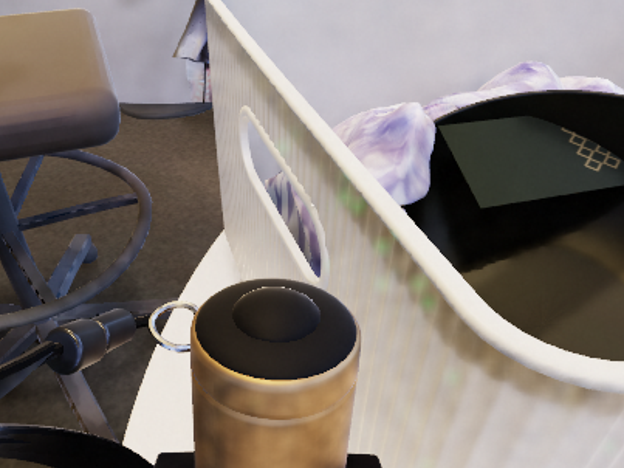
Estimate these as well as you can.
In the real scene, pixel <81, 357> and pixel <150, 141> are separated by 78.4 inches, point to point.
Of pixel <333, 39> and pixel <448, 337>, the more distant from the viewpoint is pixel <333, 39>.
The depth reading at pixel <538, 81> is 12.8 inches.
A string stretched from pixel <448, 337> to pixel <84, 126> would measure 25.8 inches.
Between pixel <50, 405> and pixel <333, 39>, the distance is 40.8 inches.
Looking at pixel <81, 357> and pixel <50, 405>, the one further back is pixel <50, 405>.
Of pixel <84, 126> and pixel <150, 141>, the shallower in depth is pixel <84, 126>.
